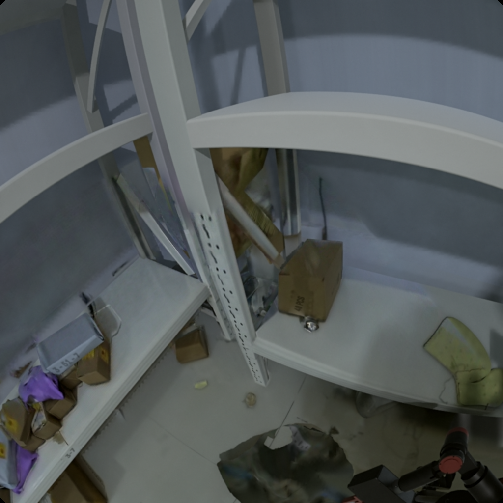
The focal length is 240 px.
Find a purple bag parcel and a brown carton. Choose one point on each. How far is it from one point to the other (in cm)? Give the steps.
Purple bag parcel: pixel (33, 388), depth ≈ 41.6 cm
Brown carton: pixel (308, 279), depth ≈ 61.5 cm
Difference across the image ≈ 84.6 cm
Depth difference = 61.5 - 41.6 = 19.9 cm
Straight-line distance = √(difference across the image² + depth difference²) = √(84.6² + 19.9²) = 86.9 cm
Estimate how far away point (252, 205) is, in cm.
70.6
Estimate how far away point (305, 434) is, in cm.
64.2
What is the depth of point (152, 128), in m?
0.48
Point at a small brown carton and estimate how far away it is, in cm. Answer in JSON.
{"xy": [194, 347], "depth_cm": 96.2}
